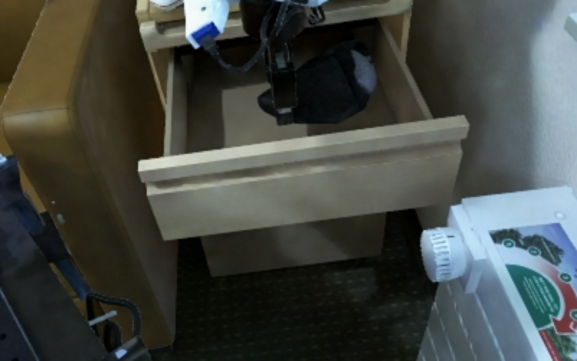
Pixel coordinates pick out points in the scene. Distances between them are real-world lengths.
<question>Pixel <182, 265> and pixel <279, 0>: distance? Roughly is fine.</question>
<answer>about 90 cm</answer>
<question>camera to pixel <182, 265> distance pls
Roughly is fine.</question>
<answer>about 132 cm</answer>
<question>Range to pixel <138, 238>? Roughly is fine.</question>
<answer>about 91 cm</answer>
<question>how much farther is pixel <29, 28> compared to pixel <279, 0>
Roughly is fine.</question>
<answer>about 53 cm</answer>
